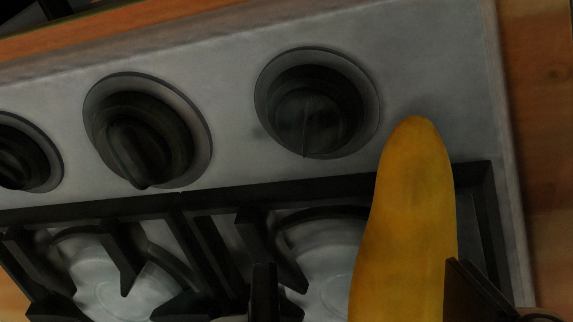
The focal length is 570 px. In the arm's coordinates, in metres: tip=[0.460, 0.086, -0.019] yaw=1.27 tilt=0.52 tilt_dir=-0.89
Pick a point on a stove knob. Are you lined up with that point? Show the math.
Stove knob: pixel (310, 121)
Spot straight below the gripper: (375, 207)
Offset right in the image ≈ -0.029 m
Offset up in the image ≈ 0.018 m
Image right, in the arm's axes = (cos(yaw), sin(yaw)) = (cos(1.27), sin(1.27)) = (0.296, 0.955)
Image up, in the arm's axes = (-sin(yaw), cos(yaw)) = (-0.955, 0.296)
Move = offset right · image right + offset up · image up = -0.029 · (0.296, 0.955) + 0.018 · (-0.955, 0.296) = (-0.026, -0.022) m
Target = tip + move = (0.460, 0.086) + (-0.026, -0.022) = (0.434, 0.064) m
Length of the move = √((-0.026)² + (-0.022)²) = 0.034 m
Lined up (within 0.02 m)? 0.034 ≥ 0.02, so no
